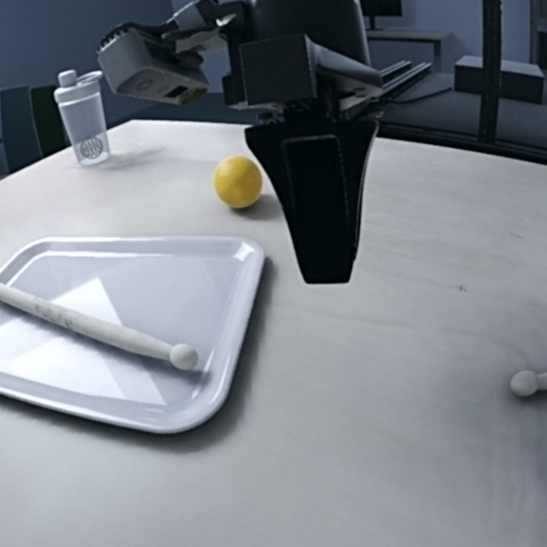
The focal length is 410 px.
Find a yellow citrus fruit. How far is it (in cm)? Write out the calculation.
Pixel: (236, 188)
Edges: (237, 155), (237, 207)
Size in the image = 207 − 155 = 52 px
True size ≈ 5.4 cm
Depth = focal length × true size / size in the image = 410 × 5.4 / 52 = 42.6 cm
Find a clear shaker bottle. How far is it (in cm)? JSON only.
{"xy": [89, 124], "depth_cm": 60.8}
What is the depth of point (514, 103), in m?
0.76
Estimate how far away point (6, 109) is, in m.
1.69
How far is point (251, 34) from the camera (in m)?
0.17
